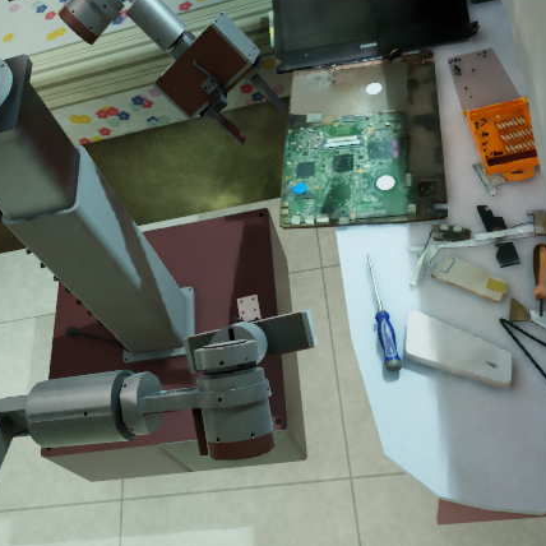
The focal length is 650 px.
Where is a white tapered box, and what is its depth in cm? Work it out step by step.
Location: (489, 368)
Edge pixels: (451, 372), (464, 332)
Size in the image = sqrt((464 - 451)^2 + (372 - 332)^2) = 42 px
True size: about 5.8 cm
Distance = focal length * true size / size in the image = 650 * 5.8 / 42 = 89.8 cm
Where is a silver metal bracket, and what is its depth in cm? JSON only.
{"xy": [505, 235], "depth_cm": 96.3}
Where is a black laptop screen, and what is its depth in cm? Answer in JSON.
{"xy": [419, 8], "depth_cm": 123.9}
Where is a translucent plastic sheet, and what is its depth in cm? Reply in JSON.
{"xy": [499, 86], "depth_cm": 110.5}
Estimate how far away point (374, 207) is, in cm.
104.9
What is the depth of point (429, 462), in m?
0.849
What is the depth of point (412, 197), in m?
1.037
